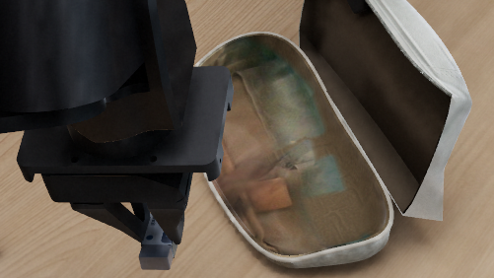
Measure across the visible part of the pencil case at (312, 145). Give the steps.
Actual size ≈ 17.3 cm
Endpoints: (225, 212), (445, 45)
Size in the image = sqrt((445 - 225)^2 + (212 - 45)^2) = 276 px
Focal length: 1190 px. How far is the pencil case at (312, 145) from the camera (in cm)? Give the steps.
Depth = focal length * actual size / size in the image = 1190 * 17.3 / 276 = 74.6 cm
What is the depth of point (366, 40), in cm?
79.9
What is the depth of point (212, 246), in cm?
75.8
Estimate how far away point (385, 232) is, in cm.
72.4
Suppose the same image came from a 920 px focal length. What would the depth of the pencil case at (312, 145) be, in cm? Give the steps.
Depth = focal length * actual size / size in the image = 920 * 17.3 / 276 = 57.7 cm
